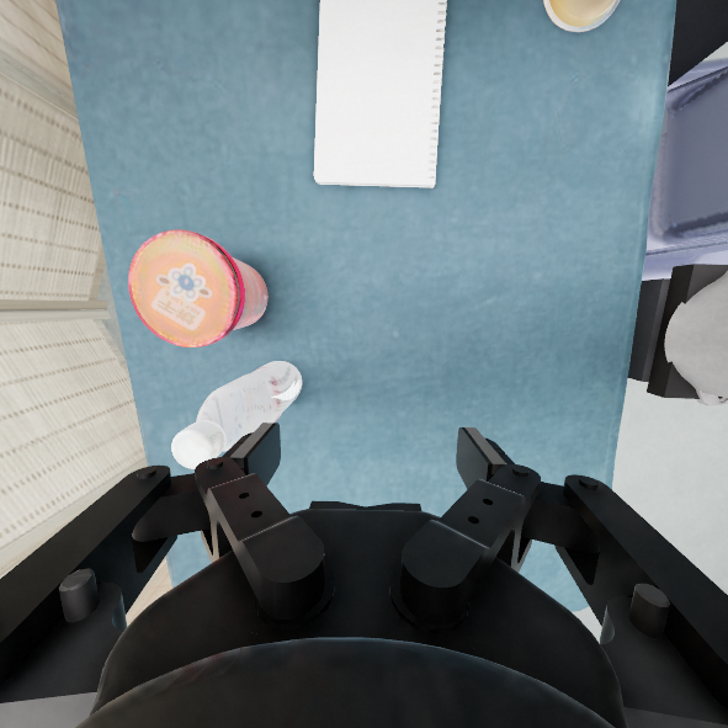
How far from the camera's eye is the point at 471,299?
407mm

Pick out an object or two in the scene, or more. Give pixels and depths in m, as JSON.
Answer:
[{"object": "white spiral notebook", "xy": [375, 115], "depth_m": 0.365}, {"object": "clear water bottle", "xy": [258, 402], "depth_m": 0.288}]

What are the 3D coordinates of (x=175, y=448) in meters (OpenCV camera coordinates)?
(-0.140, 0.063, 0.229)

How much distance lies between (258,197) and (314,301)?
14.8 centimetres

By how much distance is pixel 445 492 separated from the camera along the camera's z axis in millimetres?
463

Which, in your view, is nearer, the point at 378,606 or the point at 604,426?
the point at 378,606

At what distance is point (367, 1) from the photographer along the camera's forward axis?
1.131 feet

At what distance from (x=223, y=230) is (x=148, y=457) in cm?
36.1

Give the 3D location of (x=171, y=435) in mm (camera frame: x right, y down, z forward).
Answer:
(-291, 108, 468)

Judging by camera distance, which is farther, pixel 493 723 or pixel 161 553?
pixel 161 553

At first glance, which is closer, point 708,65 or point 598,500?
point 598,500

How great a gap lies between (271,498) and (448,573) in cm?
4.5

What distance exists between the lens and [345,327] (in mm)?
423

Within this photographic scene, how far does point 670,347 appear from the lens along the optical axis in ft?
1.25

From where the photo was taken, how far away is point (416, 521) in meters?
0.08

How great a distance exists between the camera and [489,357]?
0.42 meters

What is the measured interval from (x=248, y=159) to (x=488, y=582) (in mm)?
480

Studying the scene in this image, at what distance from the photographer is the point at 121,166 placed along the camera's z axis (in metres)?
0.40
